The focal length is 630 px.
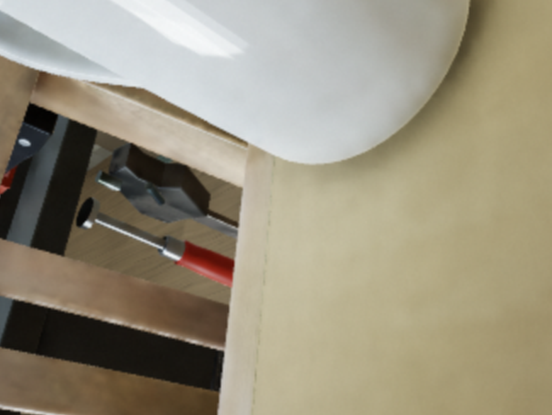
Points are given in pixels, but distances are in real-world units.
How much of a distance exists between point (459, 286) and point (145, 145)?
24.7 cm

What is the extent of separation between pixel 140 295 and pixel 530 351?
0.740 feet

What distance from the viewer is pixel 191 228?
182.0 cm

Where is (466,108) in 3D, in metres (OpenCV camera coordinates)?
(0.048, -0.025, 0.158)

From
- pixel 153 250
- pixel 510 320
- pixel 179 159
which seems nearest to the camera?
pixel 510 320

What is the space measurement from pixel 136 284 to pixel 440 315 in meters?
0.204

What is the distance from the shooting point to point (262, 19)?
13.2 centimetres

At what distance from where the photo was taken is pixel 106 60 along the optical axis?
0.481 feet

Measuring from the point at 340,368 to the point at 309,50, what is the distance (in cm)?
7.7

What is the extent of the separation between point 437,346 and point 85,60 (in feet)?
0.461

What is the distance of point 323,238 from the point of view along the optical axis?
179 mm

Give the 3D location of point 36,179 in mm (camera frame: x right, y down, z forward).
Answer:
(-145, -17, 385)

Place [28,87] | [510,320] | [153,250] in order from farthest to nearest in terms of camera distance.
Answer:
1. [153,250]
2. [28,87]
3. [510,320]

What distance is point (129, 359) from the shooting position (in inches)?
18.17

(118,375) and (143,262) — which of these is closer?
(118,375)

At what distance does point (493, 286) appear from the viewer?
133 millimetres

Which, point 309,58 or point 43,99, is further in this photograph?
point 43,99

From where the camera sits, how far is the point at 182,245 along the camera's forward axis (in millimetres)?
474

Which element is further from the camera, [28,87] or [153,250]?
[153,250]

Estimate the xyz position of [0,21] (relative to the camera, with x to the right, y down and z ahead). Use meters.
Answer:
(-0.085, -0.057, 0.198)

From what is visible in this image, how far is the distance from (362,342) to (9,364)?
0.600 feet

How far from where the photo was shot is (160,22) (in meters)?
0.130

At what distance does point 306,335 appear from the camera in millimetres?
169
